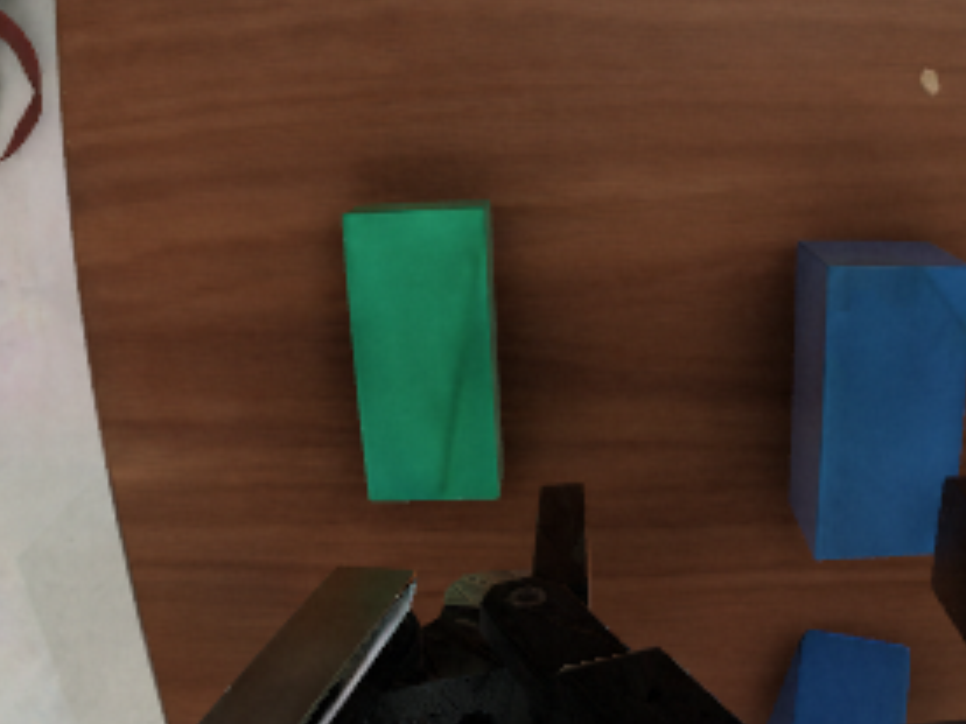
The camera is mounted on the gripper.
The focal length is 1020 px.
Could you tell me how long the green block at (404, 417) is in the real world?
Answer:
about 6.1 cm
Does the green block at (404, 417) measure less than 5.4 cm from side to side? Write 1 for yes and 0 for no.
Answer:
1
